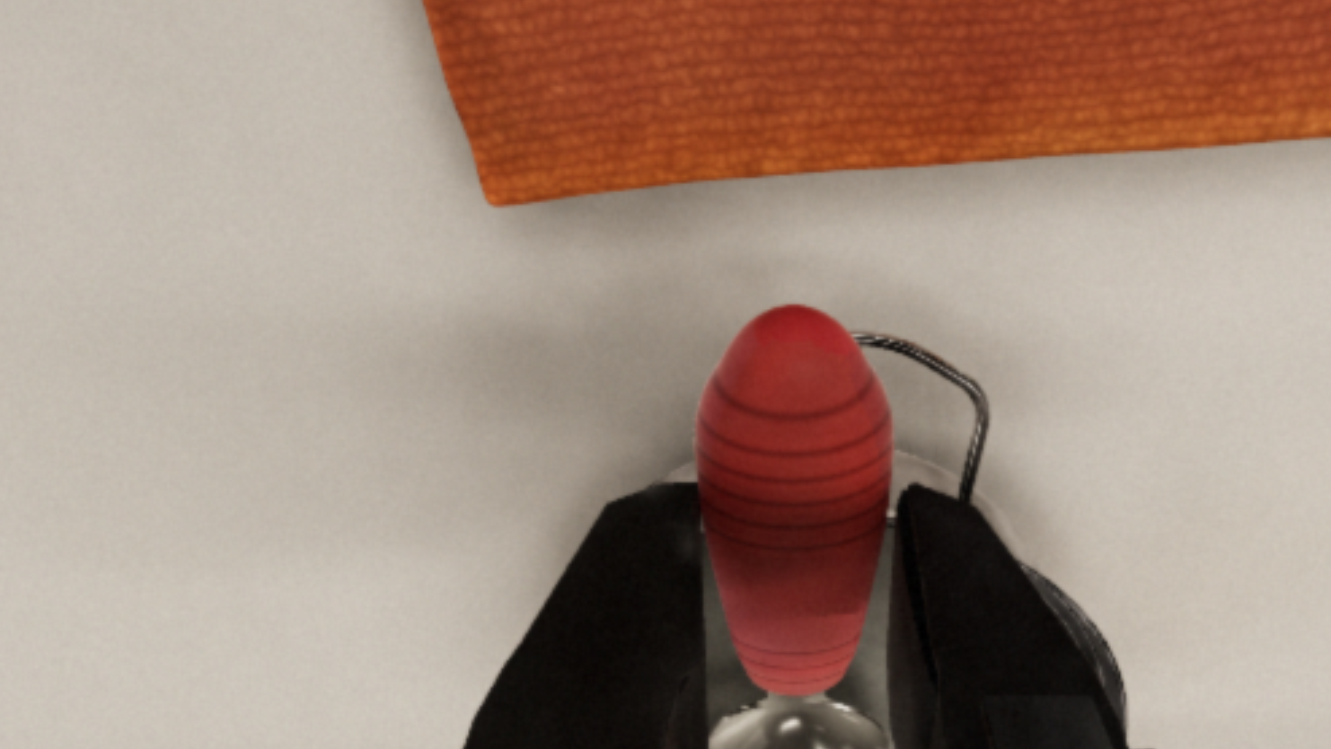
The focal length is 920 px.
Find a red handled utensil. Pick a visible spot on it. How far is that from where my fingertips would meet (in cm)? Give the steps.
Where the fingertips would meet: pixel (794, 548), depth ~ 11.6 cm
Red handled utensil: pixel (806, 564), depth ~ 11.2 cm
Forward = object depth - fingertip depth = 11.2 - 11.6 = -0.4 cm
Right of the fingertips ~ 0.2 cm
Down from the fingertips ~ 0.1 cm
Total distance = sqrt(forward**2 + right**2 + down**2) = sqrt((-0.4)**2 + 0.2**2 + 0.1**2) = 0.5 cm
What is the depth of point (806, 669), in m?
0.138
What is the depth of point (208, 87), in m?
0.123
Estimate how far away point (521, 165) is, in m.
0.120
